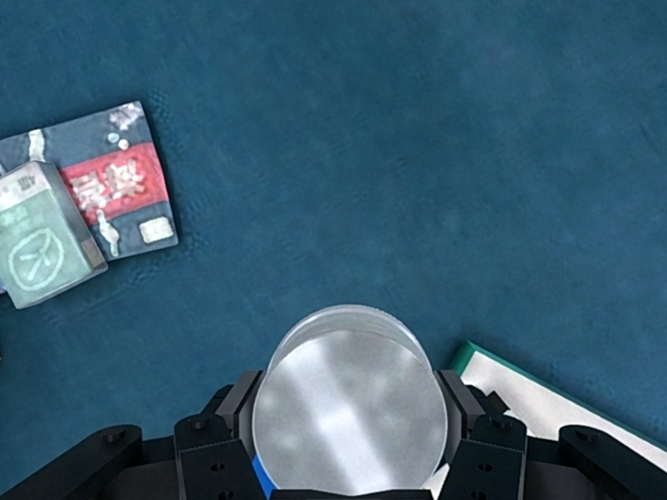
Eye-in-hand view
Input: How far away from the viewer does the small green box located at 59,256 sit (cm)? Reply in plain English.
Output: Roughly 27.3 cm.
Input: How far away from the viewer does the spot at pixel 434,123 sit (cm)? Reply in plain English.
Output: Roughly 29.1 cm.
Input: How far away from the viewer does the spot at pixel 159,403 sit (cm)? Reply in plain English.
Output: Roughly 31.2 cm.
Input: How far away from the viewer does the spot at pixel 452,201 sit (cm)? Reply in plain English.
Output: Roughly 29.5 cm.
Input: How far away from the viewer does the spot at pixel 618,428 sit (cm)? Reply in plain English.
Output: Roughly 27.5 cm.
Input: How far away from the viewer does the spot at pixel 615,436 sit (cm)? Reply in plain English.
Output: Roughly 27.6 cm.
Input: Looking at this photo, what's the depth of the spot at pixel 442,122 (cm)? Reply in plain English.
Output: Somewhere near 29.1 cm.
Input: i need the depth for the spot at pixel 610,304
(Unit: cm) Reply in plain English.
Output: Close to 29.6 cm.
